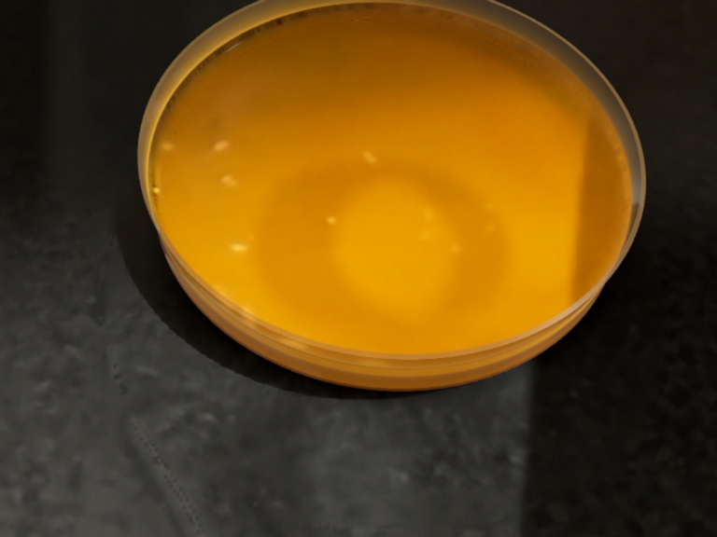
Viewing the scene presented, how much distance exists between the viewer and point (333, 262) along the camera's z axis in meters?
0.28

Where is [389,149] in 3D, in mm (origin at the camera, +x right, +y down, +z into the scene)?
(7, -27, 304)

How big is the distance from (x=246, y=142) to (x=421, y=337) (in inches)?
2.57

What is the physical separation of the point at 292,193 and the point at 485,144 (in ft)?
0.15

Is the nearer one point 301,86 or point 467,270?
point 467,270

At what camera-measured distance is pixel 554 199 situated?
0.975 feet

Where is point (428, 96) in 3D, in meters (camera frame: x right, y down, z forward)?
(0.017, -0.041, 0.315)

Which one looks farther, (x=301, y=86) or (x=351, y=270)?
(x=301, y=86)

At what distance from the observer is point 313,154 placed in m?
0.30

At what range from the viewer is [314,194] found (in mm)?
294

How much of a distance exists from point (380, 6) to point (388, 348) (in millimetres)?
102

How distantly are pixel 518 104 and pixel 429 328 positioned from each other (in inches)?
2.75

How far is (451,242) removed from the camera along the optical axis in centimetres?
28.8

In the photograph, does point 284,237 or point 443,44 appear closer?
point 284,237

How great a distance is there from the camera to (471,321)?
0.28 m

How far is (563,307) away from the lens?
0.916 ft

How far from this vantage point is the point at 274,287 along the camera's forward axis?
0.28 meters

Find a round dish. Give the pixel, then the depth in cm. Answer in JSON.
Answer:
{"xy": [489, 131], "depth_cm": 30.9}
